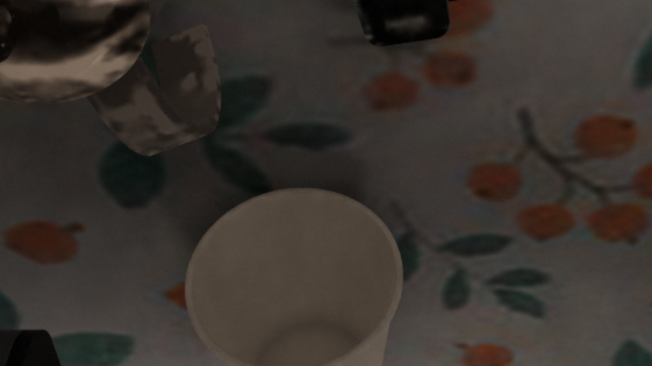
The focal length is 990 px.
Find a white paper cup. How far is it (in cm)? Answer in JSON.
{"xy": [287, 317], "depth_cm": 41.3}
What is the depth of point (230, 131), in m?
0.350
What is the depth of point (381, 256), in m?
0.362
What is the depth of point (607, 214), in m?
0.376
